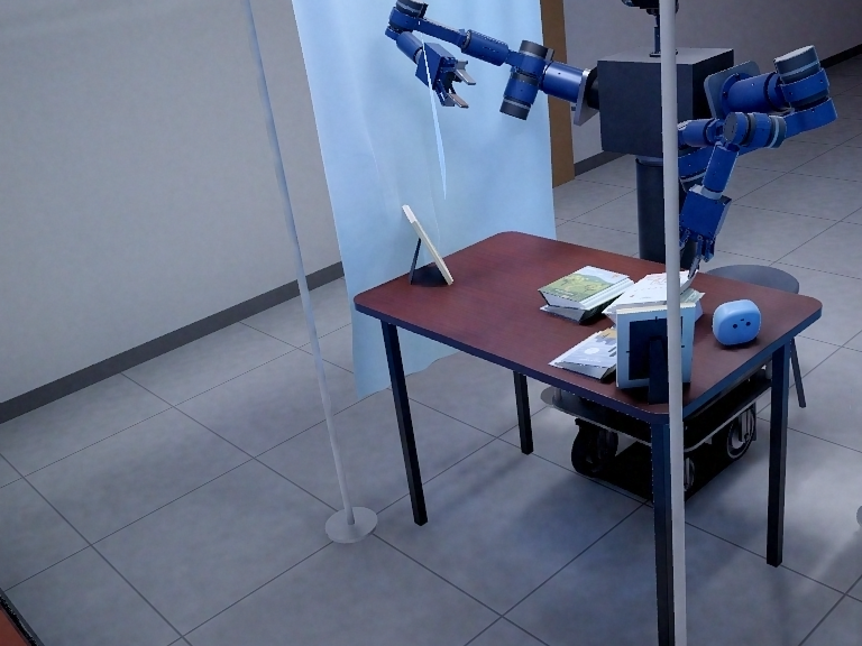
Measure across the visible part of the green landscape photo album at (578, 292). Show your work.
Real span ≈ 19.3 cm
Edge pixels: (550, 306), (619, 273)
Apparent span = √((619 − 550)² + (306 − 273)²) = 76 px
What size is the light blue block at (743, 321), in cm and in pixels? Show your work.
Real span ≈ 9.6 cm
Edge pixels: (713, 321), (760, 321)
Apparent span = 760 − 713 = 47 px
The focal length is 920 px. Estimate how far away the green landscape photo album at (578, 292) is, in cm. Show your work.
Distance from the camera = focal length × real span ÷ apparent span = 920 × 19.3 ÷ 76 = 233.6 cm
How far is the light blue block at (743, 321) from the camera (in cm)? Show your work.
Distance from the camera = focal length × real span ÷ apparent span = 920 × 9.6 ÷ 47 = 187.9 cm
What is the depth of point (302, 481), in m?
3.037
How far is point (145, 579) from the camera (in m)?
2.682
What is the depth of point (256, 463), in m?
3.174
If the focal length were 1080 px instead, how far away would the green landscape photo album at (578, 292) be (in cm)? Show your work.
Distance from the camera = focal length × real span ÷ apparent span = 1080 × 19.3 ÷ 76 = 274.3 cm
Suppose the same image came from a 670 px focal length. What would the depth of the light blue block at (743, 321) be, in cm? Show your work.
Distance from the camera = focal length × real span ÷ apparent span = 670 × 9.6 ÷ 47 = 136.9 cm
